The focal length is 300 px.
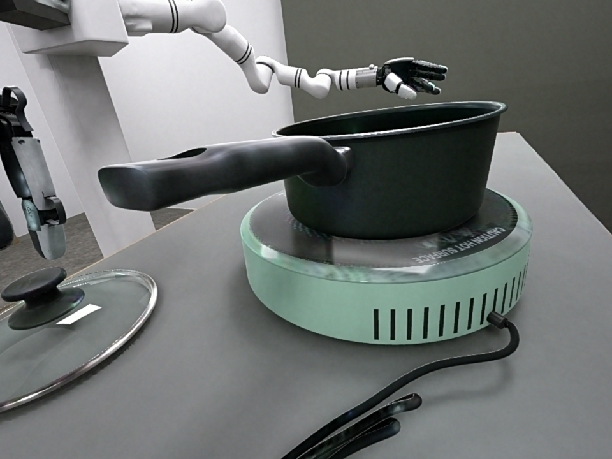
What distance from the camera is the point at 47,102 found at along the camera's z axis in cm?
68.6

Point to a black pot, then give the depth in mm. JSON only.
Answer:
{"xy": [333, 173], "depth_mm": 184}

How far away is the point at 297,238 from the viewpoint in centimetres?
25.8

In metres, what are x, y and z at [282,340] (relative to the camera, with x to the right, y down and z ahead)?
(-0.021, 0.092, 0.249)

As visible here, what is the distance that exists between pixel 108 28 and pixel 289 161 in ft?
2.455

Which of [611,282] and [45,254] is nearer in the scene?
[45,254]

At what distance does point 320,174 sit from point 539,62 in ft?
5.977

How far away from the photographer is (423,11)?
1551 millimetres

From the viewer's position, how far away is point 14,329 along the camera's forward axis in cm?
24.5

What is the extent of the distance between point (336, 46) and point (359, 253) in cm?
188.6

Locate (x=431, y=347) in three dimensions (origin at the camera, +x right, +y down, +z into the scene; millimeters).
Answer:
(92, 88, 231)

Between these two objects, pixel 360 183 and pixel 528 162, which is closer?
pixel 360 183

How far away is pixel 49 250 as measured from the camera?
21.4cm

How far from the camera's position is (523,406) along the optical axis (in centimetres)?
18.7

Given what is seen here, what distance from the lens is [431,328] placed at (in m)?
0.212

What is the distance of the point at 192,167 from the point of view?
9.1cm

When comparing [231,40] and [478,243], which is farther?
[231,40]

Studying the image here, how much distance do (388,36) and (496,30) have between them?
1.614ft
